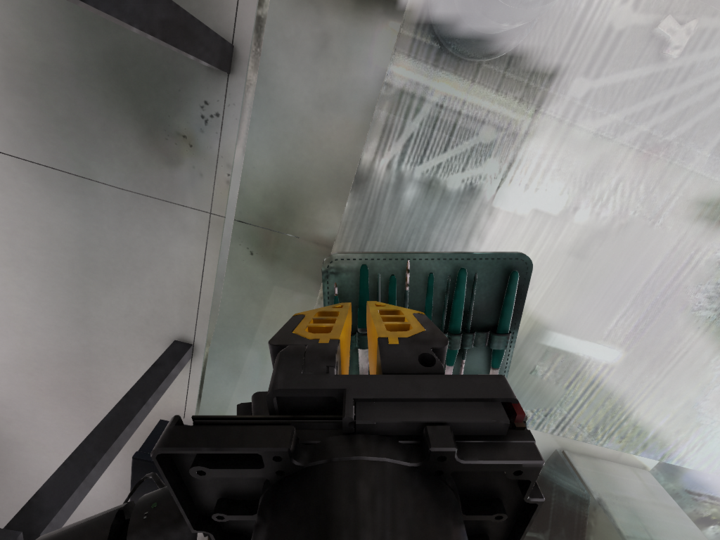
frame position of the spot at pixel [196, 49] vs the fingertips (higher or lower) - Higher.
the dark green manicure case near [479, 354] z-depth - 219 mm.
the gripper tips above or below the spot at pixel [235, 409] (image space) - Above.
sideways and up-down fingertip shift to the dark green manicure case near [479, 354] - 84 mm right / 52 mm down.
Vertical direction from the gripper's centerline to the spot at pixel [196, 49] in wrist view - Up.
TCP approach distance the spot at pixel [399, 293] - 26 mm.
